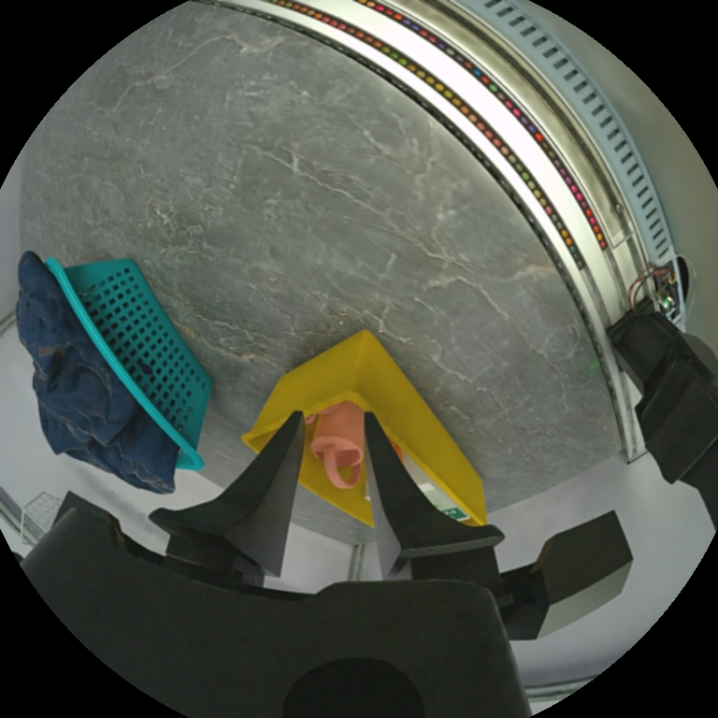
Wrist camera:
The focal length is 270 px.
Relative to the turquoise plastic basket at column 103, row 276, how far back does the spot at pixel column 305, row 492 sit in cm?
Approximately 28.4 cm.

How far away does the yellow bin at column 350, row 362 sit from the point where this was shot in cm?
Approximately 19.4 cm.

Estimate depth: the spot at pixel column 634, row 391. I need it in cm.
Approximately 21.9 cm.

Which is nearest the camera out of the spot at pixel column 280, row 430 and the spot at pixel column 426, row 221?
The spot at pixel column 280, row 430.

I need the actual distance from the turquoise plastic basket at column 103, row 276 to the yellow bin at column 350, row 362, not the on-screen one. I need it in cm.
Approximately 24.5 cm.

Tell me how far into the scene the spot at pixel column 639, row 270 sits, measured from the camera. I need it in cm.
Approximately 15.2 cm.

